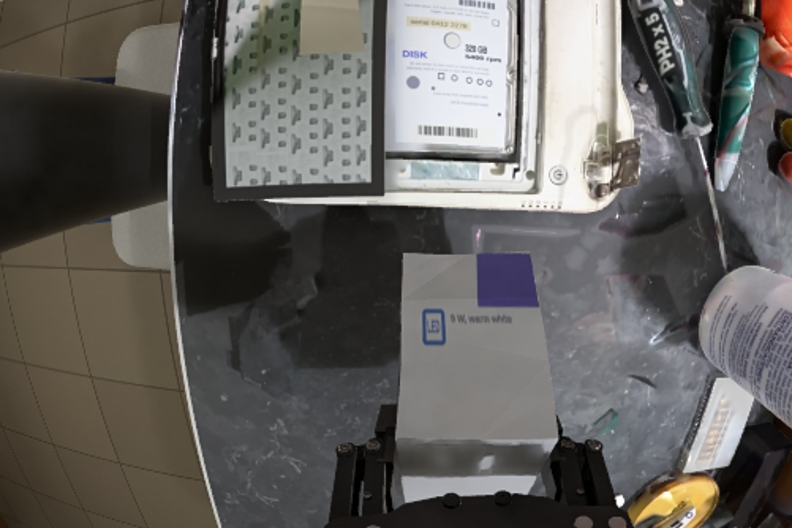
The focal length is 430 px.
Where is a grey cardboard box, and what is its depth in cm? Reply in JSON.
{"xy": [459, 365], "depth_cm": 15.1}
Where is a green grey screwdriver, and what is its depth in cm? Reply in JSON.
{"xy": [645, 8], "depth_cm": 19.4}
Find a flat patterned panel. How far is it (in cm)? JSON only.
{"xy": [294, 68], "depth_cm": 19.5}
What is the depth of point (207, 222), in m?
0.243
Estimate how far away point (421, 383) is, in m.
0.147
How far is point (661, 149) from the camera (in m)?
0.246
